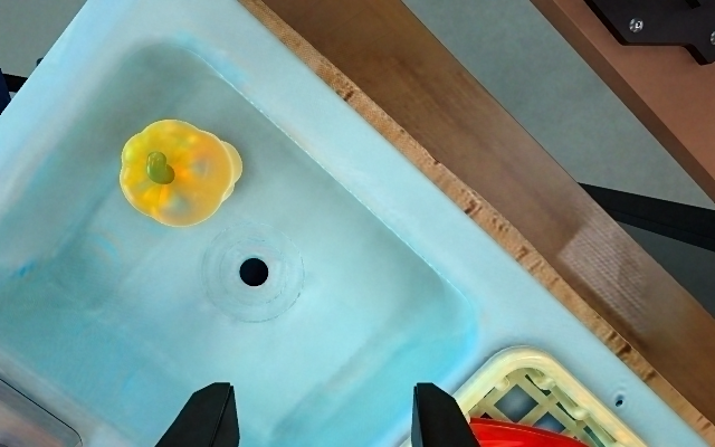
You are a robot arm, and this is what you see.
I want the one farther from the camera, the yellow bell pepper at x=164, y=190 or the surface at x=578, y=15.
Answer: the surface at x=578, y=15
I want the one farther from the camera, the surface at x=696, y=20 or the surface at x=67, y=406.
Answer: the surface at x=696, y=20
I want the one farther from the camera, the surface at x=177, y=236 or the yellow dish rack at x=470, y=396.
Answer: the surface at x=177, y=236
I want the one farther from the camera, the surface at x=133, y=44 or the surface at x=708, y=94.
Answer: the surface at x=708, y=94
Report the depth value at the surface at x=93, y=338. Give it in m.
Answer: about 0.235 metres
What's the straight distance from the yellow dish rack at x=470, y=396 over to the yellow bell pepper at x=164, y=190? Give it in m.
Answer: about 0.166 metres
